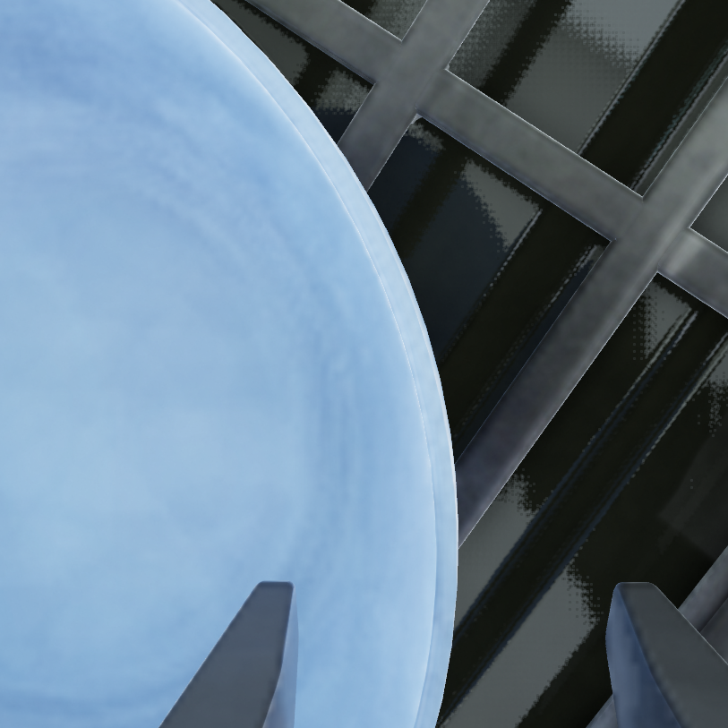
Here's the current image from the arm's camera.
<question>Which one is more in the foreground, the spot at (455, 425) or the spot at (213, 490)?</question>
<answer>the spot at (213, 490)</answer>
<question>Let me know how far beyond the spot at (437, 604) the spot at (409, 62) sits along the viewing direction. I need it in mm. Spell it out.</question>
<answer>fifty-nine millimetres</answer>
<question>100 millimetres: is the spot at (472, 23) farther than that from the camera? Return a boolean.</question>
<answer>true</answer>
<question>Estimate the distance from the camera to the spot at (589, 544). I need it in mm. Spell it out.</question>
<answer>two hundred millimetres</answer>
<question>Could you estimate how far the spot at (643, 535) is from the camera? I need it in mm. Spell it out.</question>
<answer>one hundred ninety-seven millimetres</answer>
